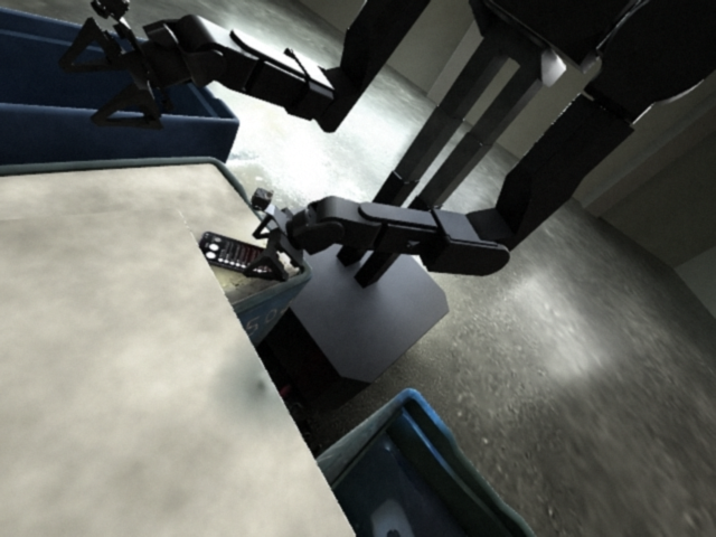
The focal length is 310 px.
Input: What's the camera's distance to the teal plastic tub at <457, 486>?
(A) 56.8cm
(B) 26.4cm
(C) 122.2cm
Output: (A) 56.8cm
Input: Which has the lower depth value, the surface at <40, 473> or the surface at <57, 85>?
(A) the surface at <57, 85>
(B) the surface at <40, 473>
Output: (B) the surface at <40, 473>
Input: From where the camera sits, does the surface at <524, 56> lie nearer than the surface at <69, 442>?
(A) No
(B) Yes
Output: (A) No
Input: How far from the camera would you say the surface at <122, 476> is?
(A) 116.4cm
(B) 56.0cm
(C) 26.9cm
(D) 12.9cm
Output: (C) 26.9cm
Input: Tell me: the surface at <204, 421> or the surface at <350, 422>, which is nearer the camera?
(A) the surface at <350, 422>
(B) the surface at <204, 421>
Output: (B) the surface at <204, 421>
